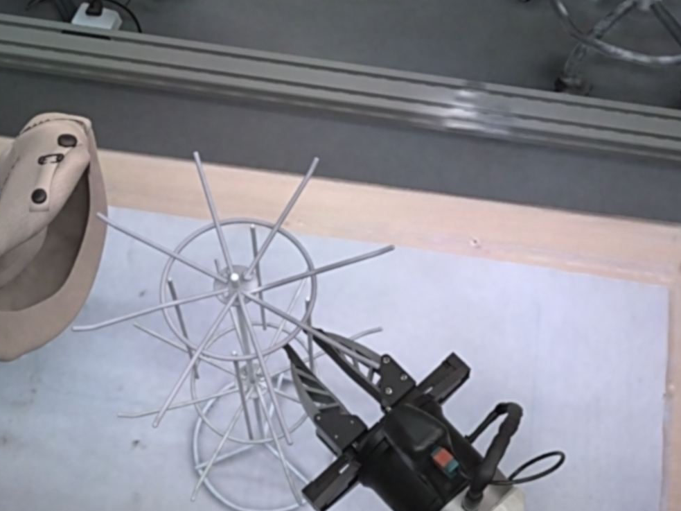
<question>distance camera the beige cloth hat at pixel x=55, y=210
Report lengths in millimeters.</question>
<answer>799</answer>
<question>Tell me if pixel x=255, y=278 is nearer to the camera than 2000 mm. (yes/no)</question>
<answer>Yes</answer>
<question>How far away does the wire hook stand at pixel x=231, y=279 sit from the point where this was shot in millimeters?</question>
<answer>803</answer>
